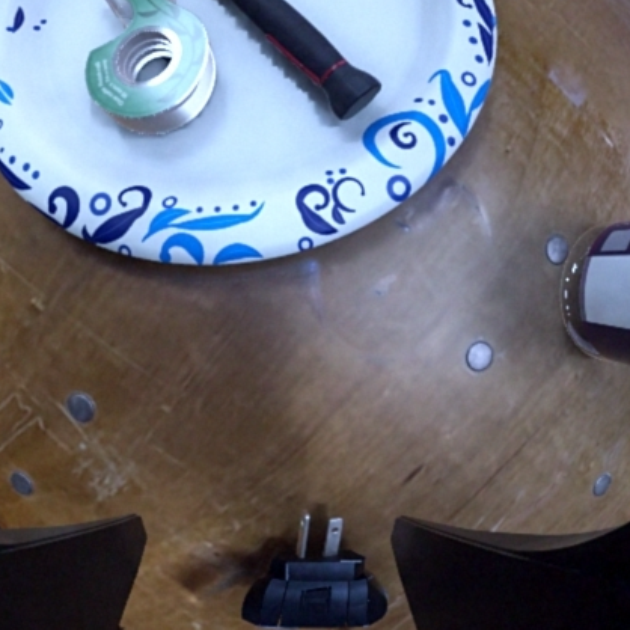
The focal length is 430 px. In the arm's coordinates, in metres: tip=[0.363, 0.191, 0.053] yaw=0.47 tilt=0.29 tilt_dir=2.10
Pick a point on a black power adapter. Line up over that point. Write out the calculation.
Black power adapter: pixel (339, 591)
Where the gripper would land: (273, 446)
Gap right in the image ≈ 0.029 m
Gap up in the image ≈ -0.062 m
Image right, in the arm's axes = (cos(yaw), sin(yaw)) = (cos(0.47), sin(0.47)) = (0.892, 0.453)
Image up, in the arm's axes = (-sin(yaw), cos(yaw)) = (-0.453, 0.892)
Move = gap right · image right + gap up · image up = 0.029 · (0.892, 0.453) + (-0.062) · (-0.453, 0.892) = (0.054, -0.042) m
Target = tip + move = (0.363, 0.191) + (0.054, -0.042) = (0.417, 0.149) m
Length of the move = √(0.054² + (-0.042)²) = 0.068 m
Lined up already (within 0.02 m)? 0.068 ≥ 0.02, so no
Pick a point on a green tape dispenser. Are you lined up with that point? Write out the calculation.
Green tape dispenser: pixel (160, 29)
Where the gripper would land: (273, 446)
Gap right in the image ≈ -0.044 m
Gap up in the image ≈ 0.172 m
Image right, in the arm's axes = (cos(yaw), sin(yaw)) = (cos(0.47), sin(0.47)) = (0.892, 0.453)
Image up, in the arm's axes = (-sin(yaw), cos(yaw)) = (-0.453, 0.892)
Move = gap right · image right + gap up · image up = -0.044 · (0.892, 0.453) + 0.172 · (-0.453, 0.892) = (-0.117, 0.133) m
Target = tip + move = (0.363, 0.191) + (-0.117, 0.133) = (0.246, 0.324) m
Length of the move = √((-0.117)² + 0.133²) = 0.177 m
Lined up (within 0.02 m)? 0.177 ≥ 0.02, so no
